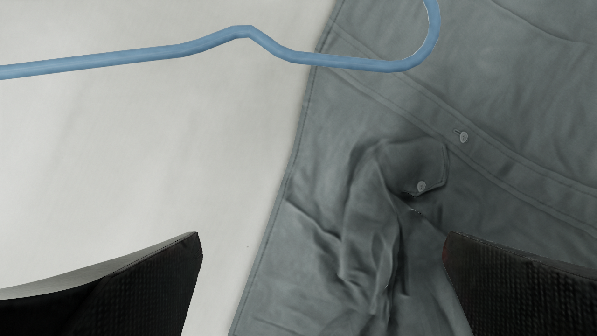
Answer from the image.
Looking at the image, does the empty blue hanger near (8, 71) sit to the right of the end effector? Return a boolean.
false
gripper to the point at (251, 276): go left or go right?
left
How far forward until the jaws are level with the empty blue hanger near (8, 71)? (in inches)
0.9
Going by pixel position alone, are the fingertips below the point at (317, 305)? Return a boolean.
false
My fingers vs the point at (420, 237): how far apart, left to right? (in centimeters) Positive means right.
9.6
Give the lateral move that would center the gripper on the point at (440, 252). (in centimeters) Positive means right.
11.2
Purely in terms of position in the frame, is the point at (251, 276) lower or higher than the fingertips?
lower
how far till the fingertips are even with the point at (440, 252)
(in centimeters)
10.0
